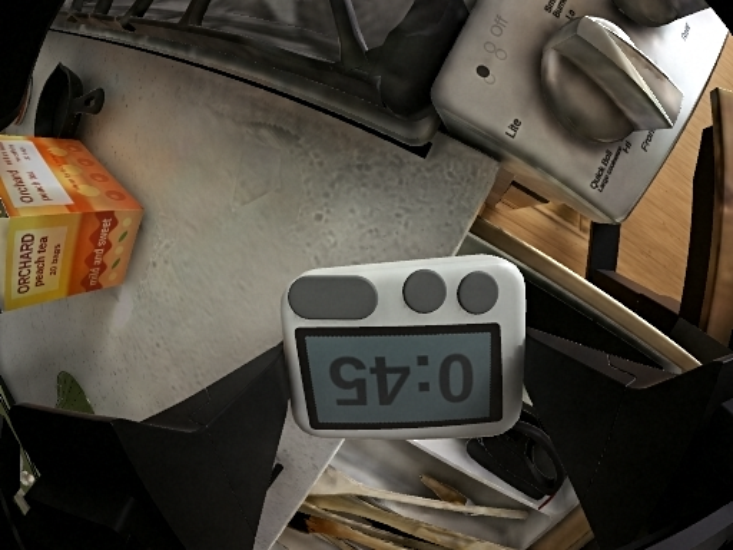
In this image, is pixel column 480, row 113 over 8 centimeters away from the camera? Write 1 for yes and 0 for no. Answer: 1
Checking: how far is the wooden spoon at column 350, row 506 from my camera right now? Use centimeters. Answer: About 34.3 centimeters.
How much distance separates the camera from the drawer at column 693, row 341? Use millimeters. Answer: About 255 millimeters.
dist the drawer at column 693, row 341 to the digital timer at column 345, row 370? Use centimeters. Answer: About 35.6 centimeters.
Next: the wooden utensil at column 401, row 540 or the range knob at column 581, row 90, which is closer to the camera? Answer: The range knob.
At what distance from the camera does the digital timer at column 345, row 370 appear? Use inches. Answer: About 4.0 inches.
